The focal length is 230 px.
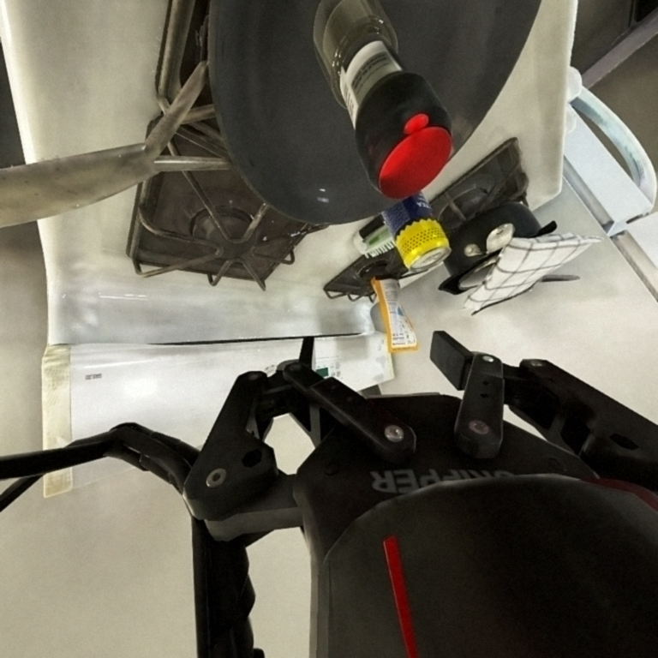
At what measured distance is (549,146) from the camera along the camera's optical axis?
1.226ft

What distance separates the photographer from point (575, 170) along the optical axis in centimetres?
51.9

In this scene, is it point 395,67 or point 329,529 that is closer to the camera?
point 329,529

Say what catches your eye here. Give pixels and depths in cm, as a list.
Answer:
- checked white towel (520, 270): 38.4 cm
- food pouch (391, 292): 54.8 cm
- grate (164, 269): 32.6 cm
- pepper grinder (409, 134): 10.3 cm

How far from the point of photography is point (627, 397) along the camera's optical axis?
473mm

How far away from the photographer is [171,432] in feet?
1.117

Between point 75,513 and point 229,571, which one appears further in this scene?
point 75,513

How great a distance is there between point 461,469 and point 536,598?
4.5cm

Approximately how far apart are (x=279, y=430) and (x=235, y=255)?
0.510 m

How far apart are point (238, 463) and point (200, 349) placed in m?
0.367

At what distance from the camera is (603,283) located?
49.2cm

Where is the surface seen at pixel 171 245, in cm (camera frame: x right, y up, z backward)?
(-23.8, 12.7, -35.5)

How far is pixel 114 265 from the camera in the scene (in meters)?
0.338

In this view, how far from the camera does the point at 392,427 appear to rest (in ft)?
0.228

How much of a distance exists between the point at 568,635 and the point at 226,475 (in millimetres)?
65

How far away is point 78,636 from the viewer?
35.1 cm

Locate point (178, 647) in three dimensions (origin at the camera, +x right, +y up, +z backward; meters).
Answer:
(-0.261, -0.553, -0.408)

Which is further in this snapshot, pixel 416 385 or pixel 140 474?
pixel 416 385
